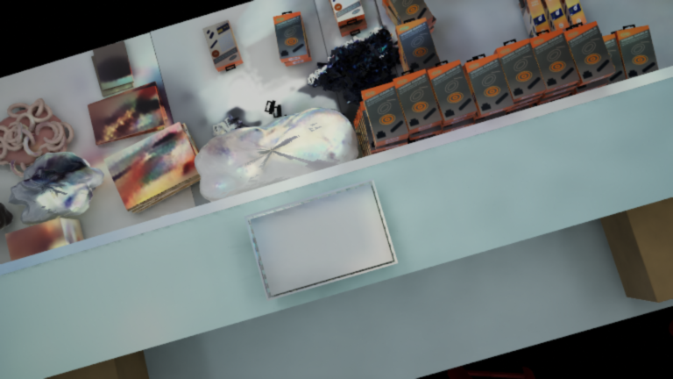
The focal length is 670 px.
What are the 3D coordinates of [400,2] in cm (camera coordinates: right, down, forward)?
(21.4, -63.1, 225.8)

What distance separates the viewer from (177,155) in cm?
236.4

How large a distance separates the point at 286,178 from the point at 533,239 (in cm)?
89.4

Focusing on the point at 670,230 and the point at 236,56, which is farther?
the point at 236,56

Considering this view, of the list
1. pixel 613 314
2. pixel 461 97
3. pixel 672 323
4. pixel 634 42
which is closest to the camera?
pixel 461 97

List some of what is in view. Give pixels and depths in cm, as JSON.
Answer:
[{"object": "video cable box", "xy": [289, 40], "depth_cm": 236.7}, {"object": "crumpled bag", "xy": [73, 191], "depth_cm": 231.7}]

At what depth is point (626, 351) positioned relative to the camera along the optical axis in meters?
3.00

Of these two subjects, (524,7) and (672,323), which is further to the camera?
(672,323)

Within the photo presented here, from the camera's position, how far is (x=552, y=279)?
2.32 m

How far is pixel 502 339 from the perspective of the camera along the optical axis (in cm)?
231.6

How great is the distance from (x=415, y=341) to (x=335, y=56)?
105.5cm

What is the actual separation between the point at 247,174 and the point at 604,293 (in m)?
1.28

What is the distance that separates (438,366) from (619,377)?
1150 mm

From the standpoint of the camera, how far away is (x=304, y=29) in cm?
241.6

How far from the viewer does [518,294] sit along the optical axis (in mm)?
2326

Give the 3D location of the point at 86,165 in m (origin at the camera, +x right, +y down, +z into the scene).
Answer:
(-0.884, -0.085, 2.366)

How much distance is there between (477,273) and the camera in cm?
234.2

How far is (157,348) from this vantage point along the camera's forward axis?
2.39 meters
